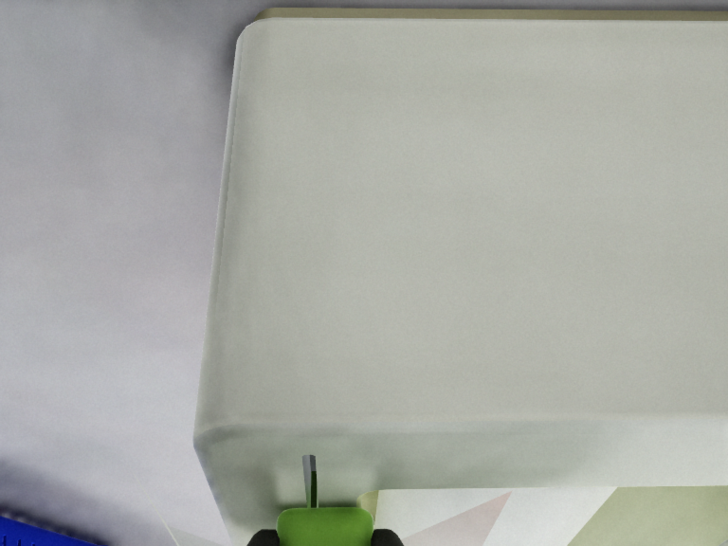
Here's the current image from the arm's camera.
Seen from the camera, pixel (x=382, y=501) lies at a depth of 177 mm.
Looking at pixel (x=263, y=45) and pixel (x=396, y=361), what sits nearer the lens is pixel (x=396, y=361).
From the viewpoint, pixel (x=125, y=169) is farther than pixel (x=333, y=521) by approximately 52 mm.
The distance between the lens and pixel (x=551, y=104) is 108 mm.
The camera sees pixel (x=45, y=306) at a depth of 192 mm.
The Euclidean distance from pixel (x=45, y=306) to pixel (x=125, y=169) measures 58 mm.
